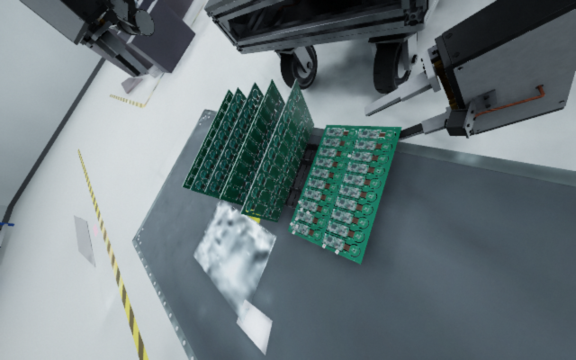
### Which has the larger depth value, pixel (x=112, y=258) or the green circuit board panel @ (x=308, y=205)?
Pixel (x=112, y=258)

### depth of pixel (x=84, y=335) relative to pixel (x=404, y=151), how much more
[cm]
68.0 cm

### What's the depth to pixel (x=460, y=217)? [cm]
26.6 cm

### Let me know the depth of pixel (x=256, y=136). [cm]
34.4 cm

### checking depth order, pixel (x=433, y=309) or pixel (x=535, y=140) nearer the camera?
Pixel (x=433, y=309)

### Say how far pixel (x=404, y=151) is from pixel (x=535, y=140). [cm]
27.6 cm

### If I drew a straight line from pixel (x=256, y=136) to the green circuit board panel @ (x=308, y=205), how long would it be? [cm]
15.3 cm

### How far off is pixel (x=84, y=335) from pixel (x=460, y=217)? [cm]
165.5 cm

